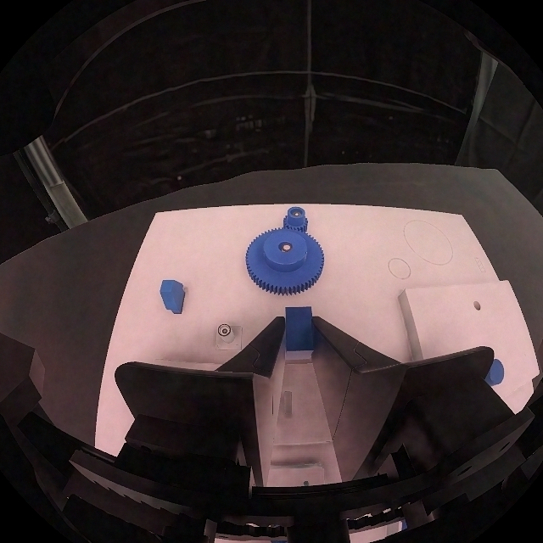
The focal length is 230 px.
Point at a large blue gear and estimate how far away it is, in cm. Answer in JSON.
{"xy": [265, 265], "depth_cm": 17.6}
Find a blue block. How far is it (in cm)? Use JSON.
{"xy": [175, 293], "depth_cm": 15.2}
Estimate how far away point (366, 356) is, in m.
0.061
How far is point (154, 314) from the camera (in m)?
0.164
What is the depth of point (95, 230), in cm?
22.9
